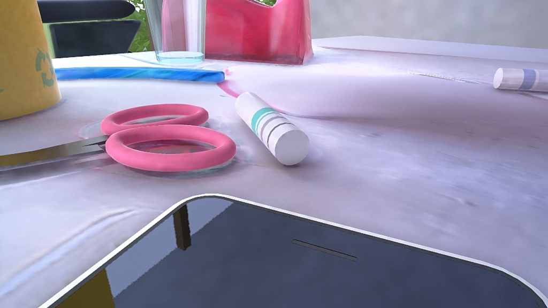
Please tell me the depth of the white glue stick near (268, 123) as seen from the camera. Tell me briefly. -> Estimated at 13.7 cm.
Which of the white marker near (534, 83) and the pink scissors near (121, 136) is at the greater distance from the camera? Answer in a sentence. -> That's the white marker.
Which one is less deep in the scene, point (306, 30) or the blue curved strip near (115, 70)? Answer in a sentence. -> That's the blue curved strip near (115, 70).
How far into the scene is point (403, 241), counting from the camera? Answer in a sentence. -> Point (403, 241) sits about 7.0 cm away.
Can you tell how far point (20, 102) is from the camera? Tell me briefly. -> Maybe 18.2 cm.
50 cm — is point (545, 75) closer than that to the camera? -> Yes.
